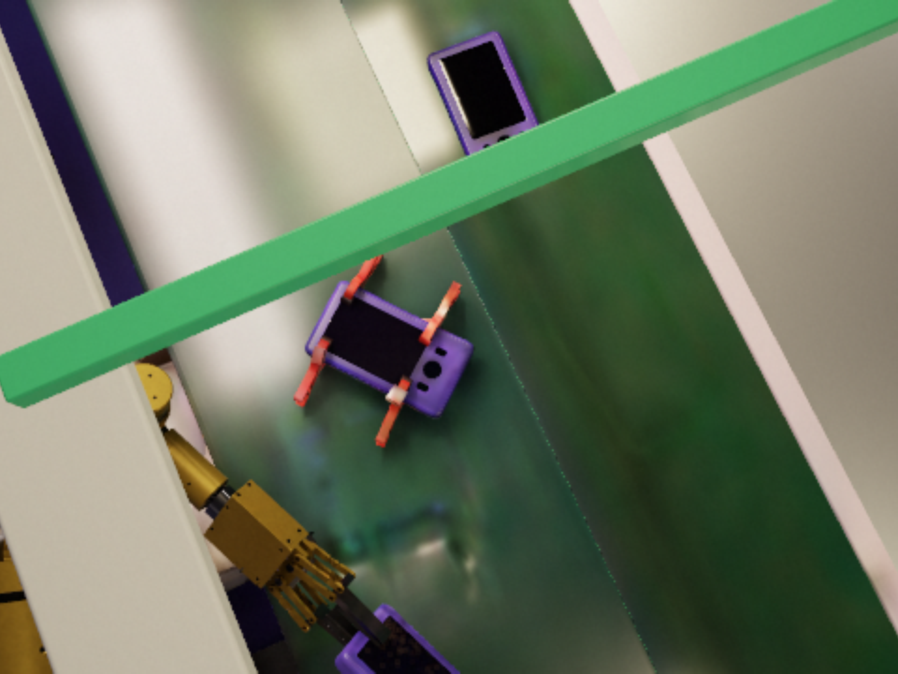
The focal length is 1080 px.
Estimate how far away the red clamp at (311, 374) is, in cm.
140.5
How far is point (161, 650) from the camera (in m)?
0.519
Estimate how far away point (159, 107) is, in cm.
152.6
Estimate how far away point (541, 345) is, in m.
1.452
